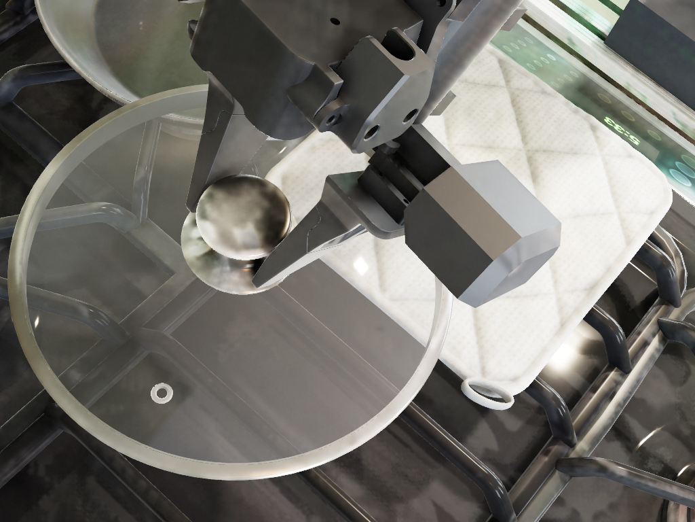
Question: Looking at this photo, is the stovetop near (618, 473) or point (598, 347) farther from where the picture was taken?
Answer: point (598, 347)

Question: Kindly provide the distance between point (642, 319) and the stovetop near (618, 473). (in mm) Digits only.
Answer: 115

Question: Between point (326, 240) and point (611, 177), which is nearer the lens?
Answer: point (326, 240)

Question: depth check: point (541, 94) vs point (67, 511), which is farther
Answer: point (541, 94)

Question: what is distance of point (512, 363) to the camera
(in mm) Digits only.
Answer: 494

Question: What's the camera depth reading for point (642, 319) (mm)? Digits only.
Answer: 566

